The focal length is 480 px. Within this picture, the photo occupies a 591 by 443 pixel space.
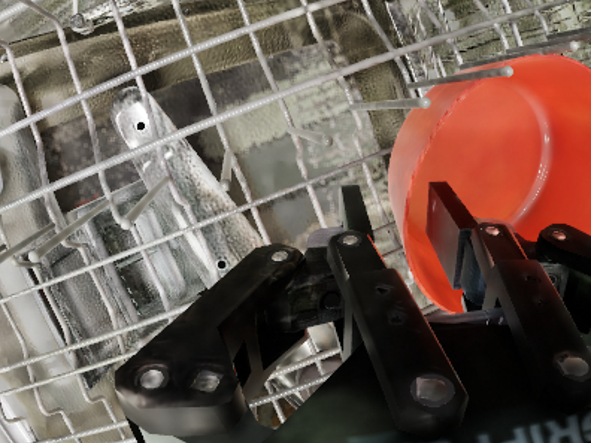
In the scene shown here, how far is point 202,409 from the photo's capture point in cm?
7.5

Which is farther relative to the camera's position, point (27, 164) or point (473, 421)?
point (27, 164)

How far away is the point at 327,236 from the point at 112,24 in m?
0.338

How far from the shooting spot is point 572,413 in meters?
0.065

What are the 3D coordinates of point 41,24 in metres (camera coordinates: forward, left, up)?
(0.720, 0.464, 0.344)

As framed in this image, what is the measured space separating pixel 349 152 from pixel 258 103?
0.353 meters

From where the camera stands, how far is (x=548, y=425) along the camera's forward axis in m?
0.065

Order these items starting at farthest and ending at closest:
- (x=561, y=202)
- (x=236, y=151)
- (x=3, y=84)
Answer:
(x=236, y=151) → (x=3, y=84) → (x=561, y=202)

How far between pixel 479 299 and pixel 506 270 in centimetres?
3.3

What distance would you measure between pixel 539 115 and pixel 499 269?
15.5cm

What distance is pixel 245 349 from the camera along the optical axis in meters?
0.103

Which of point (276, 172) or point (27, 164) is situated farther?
point (276, 172)

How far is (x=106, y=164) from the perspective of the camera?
21.1cm

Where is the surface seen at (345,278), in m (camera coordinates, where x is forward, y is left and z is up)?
(0.107, -0.011, -0.013)

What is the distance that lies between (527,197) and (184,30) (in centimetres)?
20.0

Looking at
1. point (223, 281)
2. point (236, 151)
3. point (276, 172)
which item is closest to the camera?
point (223, 281)

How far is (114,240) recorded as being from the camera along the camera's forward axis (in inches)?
14.12

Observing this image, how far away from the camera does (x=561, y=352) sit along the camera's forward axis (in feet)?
0.235

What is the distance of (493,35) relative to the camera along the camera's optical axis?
0.672m

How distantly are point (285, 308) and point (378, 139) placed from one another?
504 mm

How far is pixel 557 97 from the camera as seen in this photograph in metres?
0.197

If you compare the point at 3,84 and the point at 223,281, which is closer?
the point at 223,281

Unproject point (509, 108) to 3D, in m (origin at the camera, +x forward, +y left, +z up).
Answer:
(0.211, -0.105, 0.053)
